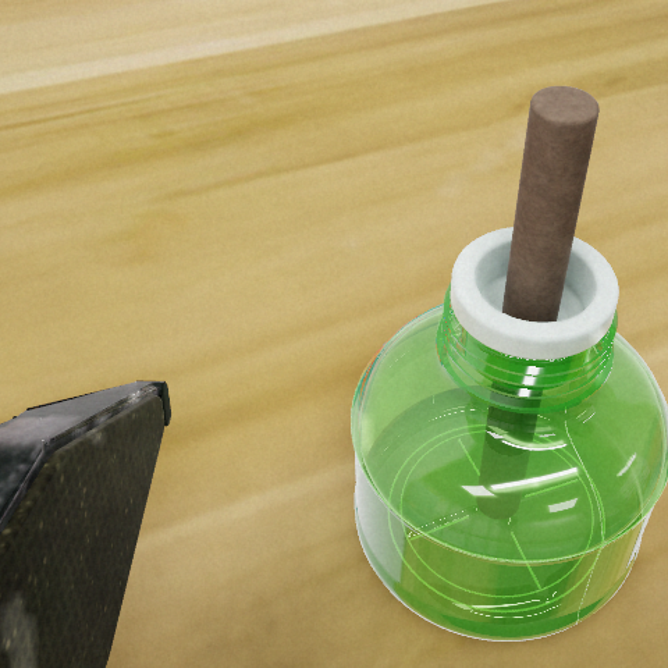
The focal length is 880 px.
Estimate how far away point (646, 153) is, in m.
0.216
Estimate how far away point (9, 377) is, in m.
0.158
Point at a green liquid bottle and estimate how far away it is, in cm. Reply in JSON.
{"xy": [521, 350], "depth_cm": 10.0}
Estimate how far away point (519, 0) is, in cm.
27.0
